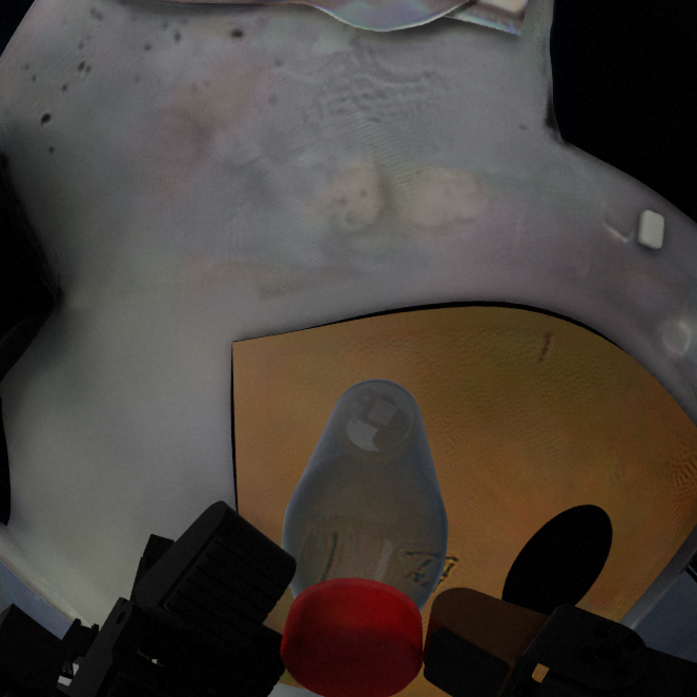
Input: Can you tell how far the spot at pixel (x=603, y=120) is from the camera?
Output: It's roughly 27.5 cm from the lens.
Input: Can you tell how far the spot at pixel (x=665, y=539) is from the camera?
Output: It's roughly 31.6 cm from the lens.
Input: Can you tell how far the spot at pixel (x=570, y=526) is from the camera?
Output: It's roughly 32.9 cm from the lens.
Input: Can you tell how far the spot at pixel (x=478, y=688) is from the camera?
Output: It's roughly 6.6 cm from the lens.
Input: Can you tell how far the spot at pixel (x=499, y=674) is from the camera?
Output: It's roughly 6.2 cm from the lens.
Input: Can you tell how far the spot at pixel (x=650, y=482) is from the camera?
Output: It's roughly 31.1 cm from the lens.
